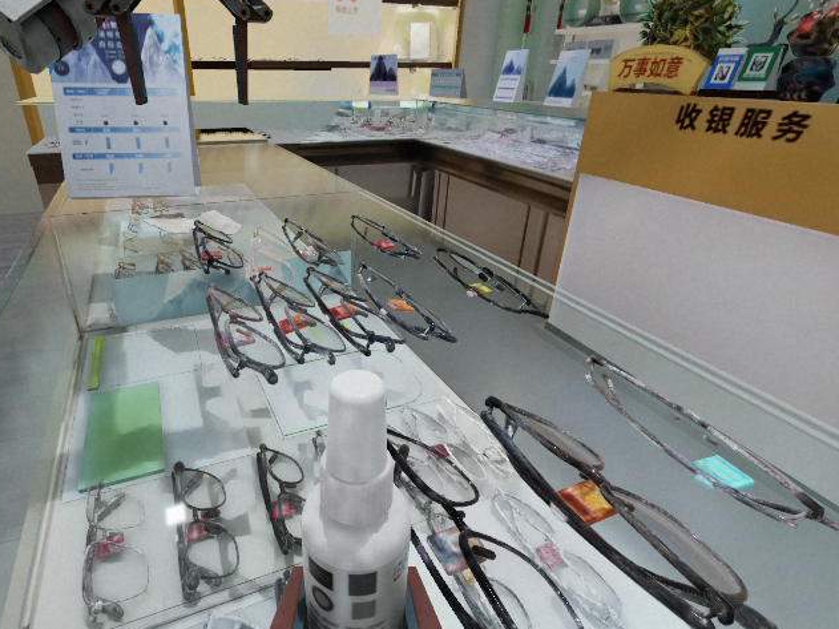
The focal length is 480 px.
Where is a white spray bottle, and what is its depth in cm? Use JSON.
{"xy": [362, 589], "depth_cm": 13.4}
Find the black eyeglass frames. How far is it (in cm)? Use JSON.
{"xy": [509, 593], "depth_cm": 18.5}
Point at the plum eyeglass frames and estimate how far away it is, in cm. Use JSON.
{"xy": [241, 339], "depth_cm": 35.9}
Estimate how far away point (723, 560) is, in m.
0.22
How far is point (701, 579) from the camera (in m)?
0.19
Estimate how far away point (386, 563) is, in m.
0.13
